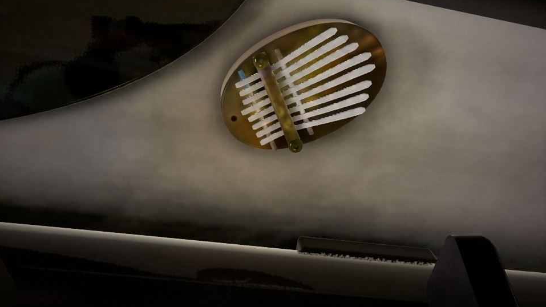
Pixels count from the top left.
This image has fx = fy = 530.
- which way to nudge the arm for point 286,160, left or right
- right
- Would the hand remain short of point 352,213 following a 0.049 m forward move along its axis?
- yes
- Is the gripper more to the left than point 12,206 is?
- no
